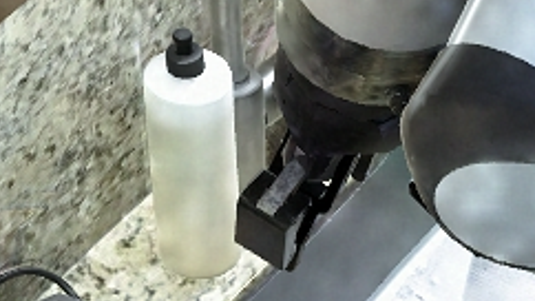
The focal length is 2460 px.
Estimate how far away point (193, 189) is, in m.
1.799
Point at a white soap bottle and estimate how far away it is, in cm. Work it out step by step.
Location: (189, 237)
Edges: (150, 168), (236, 162)
Apparent size = √((236 - 150)² + (168 - 162)²) = 86 px
Actual size ≈ 6.3 cm
Depth = focal length × actual size / apparent size = 2460 × 6.3 / 86 = 180.2 cm
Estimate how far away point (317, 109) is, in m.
1.080
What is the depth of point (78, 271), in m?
1.883
